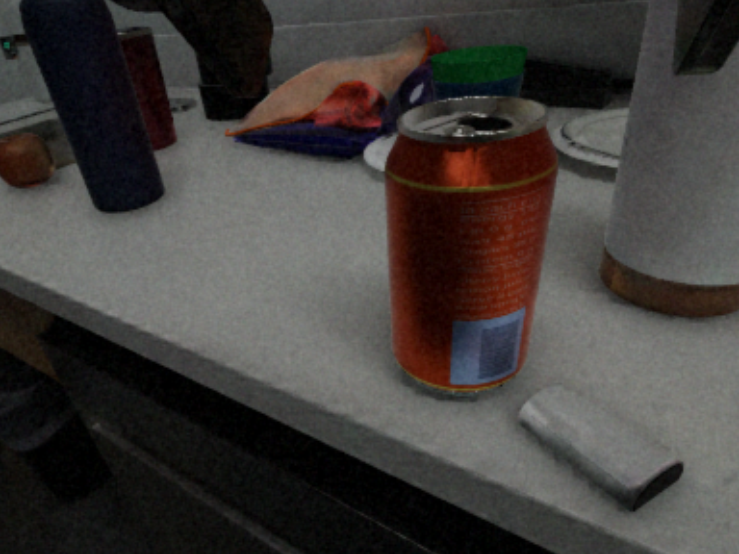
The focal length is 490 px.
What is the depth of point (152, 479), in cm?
45.8
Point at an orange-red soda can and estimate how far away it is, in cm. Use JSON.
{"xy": [466, 270], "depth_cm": 18.6}
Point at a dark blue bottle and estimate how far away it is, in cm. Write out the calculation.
Position in the image: (110, 152)
Opposite edges: (55, 107), (132, 81)
Apparent span = √((132 - 55)² + (107 - 81)²) = 81 px
Physical span ≈ 7.1 cm
Distance from the camera = focal length · physical span / apparent span = 490 · 7.1 / 81 = 43.0 cm
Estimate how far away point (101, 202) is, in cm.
48.0
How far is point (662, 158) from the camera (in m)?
0.23
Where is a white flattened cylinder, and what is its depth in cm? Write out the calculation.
Position in the image: (586, 429)
Opposite edges: (581, 472), (616, 419)
Apparent span = √((616 - 581)² + (472 - 419)²) = 64 px
Physical span ≈ 2.6 cm
Distance from the camera = focal length · physical span / apparent span = 490 · 2.6 / 64 = 19.9 cm
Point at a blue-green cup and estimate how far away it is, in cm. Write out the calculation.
Position in the image: (449, 64)
Opposite edges: (433, 68), (525, 60)
Apparent span = √((525 - 433)² + (68 - 60)²) = 92 px
Physical span ≈ 7.4 cm
Distance from the camera = focal length · physical span / apparent span = 490 · 7.4 / 92 = 39.4 cm
